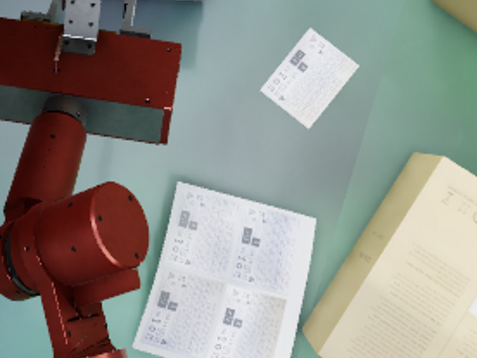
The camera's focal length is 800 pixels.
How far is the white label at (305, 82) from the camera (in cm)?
82.0
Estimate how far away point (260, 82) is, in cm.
81.9
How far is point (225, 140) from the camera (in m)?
0.818
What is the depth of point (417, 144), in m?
0.805
